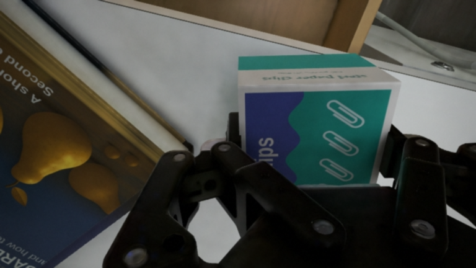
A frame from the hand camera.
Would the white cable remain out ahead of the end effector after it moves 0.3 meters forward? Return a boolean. False
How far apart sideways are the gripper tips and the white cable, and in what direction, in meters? 0.245 right
